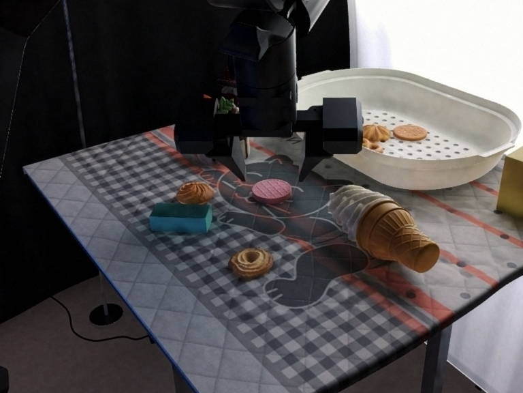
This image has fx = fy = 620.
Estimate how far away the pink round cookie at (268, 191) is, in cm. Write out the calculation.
Actual size ≈ 4.4 cm
Edge pixels: (251, 191), (291, 191)
Apparent size = 291 - 251 = 40 px
Distance = focal length × actual size / apparent size = 620 × 4.4 / 40 = 68.2 cm
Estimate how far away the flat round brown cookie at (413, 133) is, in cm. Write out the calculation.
Actual size ≈ 4.3 cm
Edge pixels: (393, 133), (426, 133)
Apparent size = 426 - 393 = 33 px
Distance = focal length × actual size / apparent size = 620 × 4.3 / 33 = 80.8 cm
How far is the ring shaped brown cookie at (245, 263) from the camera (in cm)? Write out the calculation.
Actual size ≈ 4.1 cm
Edge pixels: (229, 265), (272, 260)
Apparent size = √((272 - 229)² + (265 - 260)²) = 43 px
Distance = focal length × actual size / apparent size = 620 × 4.1 / 43 = 59.1 cm
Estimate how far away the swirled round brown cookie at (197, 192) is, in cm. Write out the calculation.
Actual size ≈ 4.0 cm
Edge pixels: (177, 192), (213, 193)
Apparent size = √((213 - 177)² + (193 - 192)²) = 36 px
Distance = focal length × actual size / apparent size = 620 × 4.0 / 36 = 68.9 cm
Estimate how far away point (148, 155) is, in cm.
80.1
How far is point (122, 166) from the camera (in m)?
0.777
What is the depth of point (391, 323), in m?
0.511
